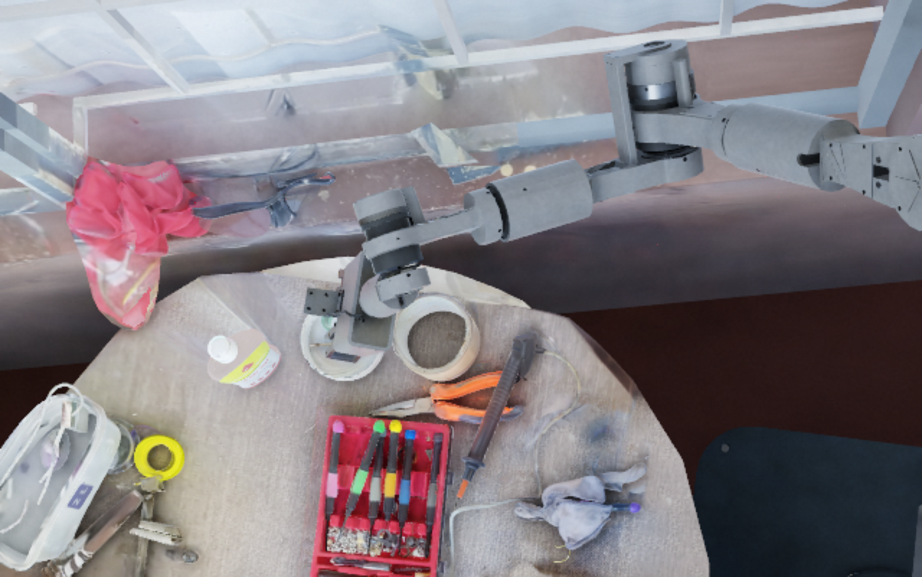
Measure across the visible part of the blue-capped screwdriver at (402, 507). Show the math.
True span ≈ 13.3 cm
Endpoints: (399, 552), (410, 430)
Apparent span = √((410 − 399)² + (552 − 430)²) = 122 px
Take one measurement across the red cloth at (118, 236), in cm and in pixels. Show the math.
True span ≈ 15.9 cm
Endpoints: (89, 282), (167, 164)
Apparent span = √((167 − 89)² + (282 − 164)²) = 141 px
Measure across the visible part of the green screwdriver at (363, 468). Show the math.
True span ≈ 14.1 cm
Endpoints: (335, 543), (381, 421)
Apparent span = √((381 − 335)² + (543 − 421)²) = 130 px
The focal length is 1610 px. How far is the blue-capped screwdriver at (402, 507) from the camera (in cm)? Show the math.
Depth = focal length × true span / apparent span = 1610 × 13.3 / 122 = 175.5 cm
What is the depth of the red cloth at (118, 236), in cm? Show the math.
Depth = focal length × true span / apparent span = 1610 × 15.9 / 141 = 181.6 cm
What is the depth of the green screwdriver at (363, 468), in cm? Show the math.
Depth = focal length × true span / apparent span = 1610 × 14.1 / 130 = 174.6 cm
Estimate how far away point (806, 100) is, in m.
1.75
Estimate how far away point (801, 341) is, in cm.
248.2
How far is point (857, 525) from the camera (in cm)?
217.0
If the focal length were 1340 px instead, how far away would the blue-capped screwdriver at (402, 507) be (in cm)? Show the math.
Depth = focal length × true span / apparent span = 1340 × 13.3 / 122 = 146.1 cm
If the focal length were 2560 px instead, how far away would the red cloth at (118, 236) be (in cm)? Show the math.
Depth = focal length × true span / apparent span = 2560 × 15.9 / 141 = 288.7 cm
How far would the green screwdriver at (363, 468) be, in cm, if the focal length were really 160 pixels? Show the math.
Depth = focal length × true span / apparent span = 160 × 14.1 / 130 = 17.4 cm
